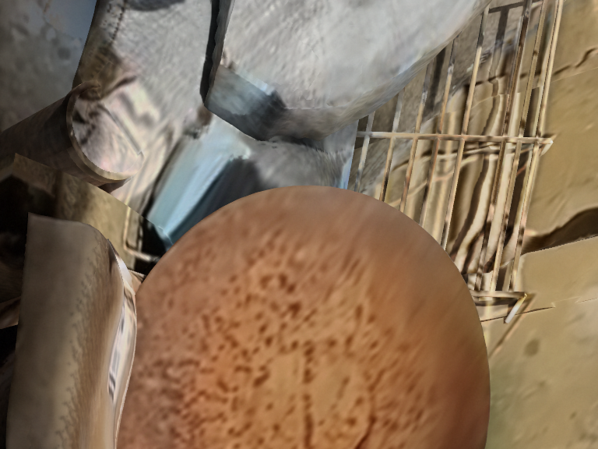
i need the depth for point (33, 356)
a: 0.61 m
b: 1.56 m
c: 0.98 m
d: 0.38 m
b
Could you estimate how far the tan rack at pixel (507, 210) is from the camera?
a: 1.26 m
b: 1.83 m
b
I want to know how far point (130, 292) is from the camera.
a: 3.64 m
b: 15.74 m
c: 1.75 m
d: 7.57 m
c
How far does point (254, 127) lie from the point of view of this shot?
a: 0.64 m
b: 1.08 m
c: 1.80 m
c
